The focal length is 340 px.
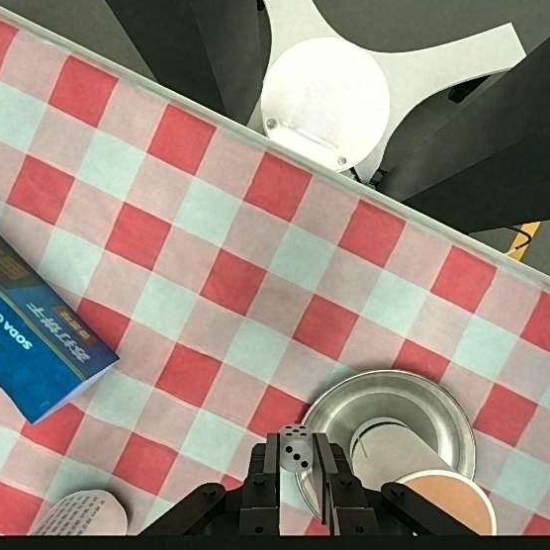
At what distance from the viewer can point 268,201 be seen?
0.863 ft

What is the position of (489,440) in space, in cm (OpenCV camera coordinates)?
(17.3, 13.4, 26.7)

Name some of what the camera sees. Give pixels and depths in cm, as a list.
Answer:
- white die [292, 448]: 16.7 cm
- blue cracker box [33, 364]: 21.9 cm

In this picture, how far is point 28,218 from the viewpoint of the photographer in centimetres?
26.6

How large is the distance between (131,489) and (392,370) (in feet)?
0.749

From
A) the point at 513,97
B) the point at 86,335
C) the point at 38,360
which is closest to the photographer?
the point at 38,360

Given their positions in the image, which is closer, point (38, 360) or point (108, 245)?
point (38, 360)

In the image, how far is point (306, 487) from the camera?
0.259 m

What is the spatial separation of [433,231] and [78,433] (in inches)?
12.66

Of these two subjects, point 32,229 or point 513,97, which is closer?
point 32,229

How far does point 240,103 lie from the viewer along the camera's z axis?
682 mm

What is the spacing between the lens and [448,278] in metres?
0.264

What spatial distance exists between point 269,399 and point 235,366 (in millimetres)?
37

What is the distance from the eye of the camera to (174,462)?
0.883 ft

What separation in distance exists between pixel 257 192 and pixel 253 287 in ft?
0.238

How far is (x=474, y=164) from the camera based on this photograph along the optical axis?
16.10 inches

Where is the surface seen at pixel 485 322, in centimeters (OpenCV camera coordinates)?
(16.5, 3.8, 26.5)

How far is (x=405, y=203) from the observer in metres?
0.645
